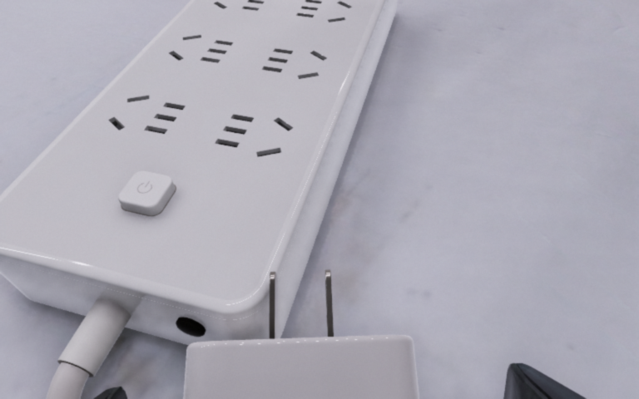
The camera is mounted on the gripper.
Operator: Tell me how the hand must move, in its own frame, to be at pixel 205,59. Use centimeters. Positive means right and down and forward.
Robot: -4.0, -6.0, 11.4
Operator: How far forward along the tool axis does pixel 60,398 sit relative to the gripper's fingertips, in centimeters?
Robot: 1.3
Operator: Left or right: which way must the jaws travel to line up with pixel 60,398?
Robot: left
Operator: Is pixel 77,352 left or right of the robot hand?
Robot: left
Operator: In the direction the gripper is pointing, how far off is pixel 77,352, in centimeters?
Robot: 2.0
